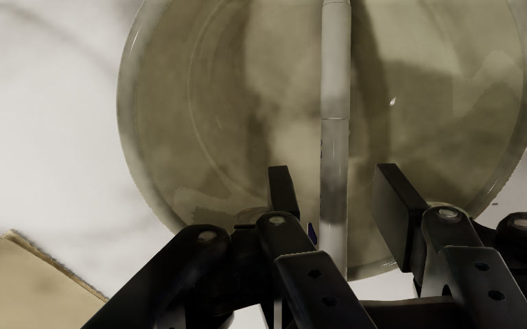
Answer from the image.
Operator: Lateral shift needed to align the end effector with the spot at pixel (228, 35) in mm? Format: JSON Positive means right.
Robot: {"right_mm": -36}
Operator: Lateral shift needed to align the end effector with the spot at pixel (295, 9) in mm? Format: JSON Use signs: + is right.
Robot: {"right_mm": -10}
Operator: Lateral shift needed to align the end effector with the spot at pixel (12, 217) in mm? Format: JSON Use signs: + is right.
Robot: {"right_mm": -144}
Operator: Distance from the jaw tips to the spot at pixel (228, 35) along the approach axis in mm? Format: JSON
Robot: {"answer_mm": 34}
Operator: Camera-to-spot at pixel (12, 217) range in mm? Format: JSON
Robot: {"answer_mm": 232}
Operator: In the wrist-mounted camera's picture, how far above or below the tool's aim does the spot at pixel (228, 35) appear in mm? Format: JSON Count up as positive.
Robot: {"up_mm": 50}
